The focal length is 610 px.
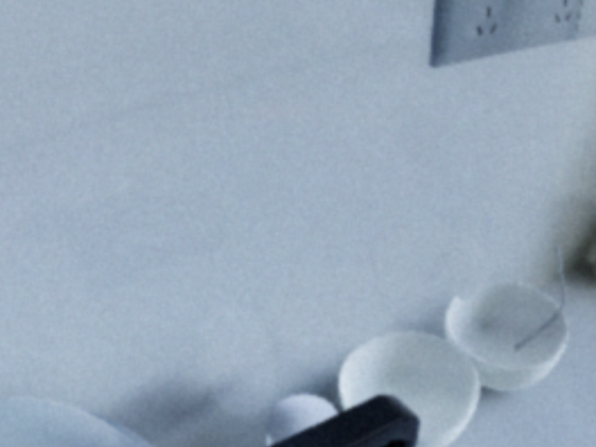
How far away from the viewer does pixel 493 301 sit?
1.921 feet

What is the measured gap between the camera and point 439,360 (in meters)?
0.527

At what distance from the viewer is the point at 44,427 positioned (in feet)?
1.019

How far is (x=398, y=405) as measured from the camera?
340mm

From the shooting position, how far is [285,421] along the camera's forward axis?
1.401 feet

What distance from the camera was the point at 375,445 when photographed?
0.321 meters

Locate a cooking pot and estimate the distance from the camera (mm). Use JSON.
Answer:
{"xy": [342, 445], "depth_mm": 303}

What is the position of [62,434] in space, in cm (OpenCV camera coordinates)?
(-13.3, 11.3, 30.7)

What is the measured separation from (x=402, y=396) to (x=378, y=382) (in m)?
0.026

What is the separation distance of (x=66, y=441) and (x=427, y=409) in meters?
0.330

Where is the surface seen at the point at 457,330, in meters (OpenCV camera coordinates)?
(0.154, 0.105, 0.574)

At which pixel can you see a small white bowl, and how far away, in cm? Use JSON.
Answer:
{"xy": [522, 328], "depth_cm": 57.8}

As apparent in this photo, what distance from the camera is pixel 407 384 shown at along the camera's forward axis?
1.770ft

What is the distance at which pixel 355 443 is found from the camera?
30.7 centimetres
